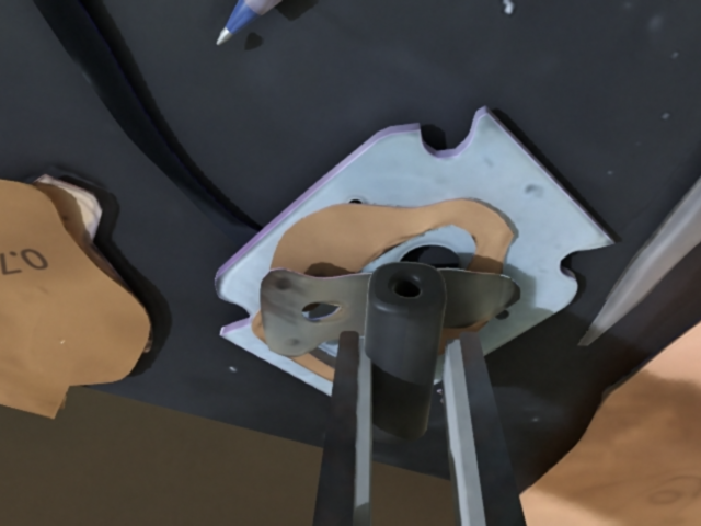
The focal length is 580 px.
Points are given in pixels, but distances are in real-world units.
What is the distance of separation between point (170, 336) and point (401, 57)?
11.1 cm

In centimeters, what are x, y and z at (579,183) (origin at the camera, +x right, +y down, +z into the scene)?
(5.6, -1.9, 13.9)

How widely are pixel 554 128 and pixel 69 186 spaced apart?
11.4 centimetres

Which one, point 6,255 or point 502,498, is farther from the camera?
point 6,255

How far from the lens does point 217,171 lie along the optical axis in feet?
0.464

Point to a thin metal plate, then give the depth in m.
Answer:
(299, 336), 0.154 m

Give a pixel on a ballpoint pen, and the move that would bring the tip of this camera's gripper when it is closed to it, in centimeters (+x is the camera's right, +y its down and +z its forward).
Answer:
(240, 11), offset (-3.4, -7.1, -2.9)

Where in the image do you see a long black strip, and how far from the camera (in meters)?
(83,37), 0.118 meters

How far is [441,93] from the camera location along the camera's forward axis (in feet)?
0.412

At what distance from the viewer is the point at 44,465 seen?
260 mm

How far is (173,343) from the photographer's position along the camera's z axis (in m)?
0.183

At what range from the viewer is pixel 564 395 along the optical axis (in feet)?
0.636

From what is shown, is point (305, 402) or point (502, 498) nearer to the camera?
point (502, 498)

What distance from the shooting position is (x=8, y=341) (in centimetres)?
17.7

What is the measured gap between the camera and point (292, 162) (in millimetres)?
139

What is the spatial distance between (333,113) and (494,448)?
0.078m

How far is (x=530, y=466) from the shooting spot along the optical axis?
224 mm

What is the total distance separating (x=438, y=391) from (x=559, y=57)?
0.370ft

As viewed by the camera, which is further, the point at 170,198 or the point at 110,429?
the point at 110,429

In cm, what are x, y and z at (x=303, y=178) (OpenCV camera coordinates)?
(-1.1, -2.1, 14.2)

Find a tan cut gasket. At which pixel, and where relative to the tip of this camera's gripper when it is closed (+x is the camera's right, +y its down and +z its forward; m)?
(335, 235), offset (-0.017, -0.030, 0.003)

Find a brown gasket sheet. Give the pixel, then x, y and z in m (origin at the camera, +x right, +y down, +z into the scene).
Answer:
(24, 306), at (-0.091, 0.012, 0.167)
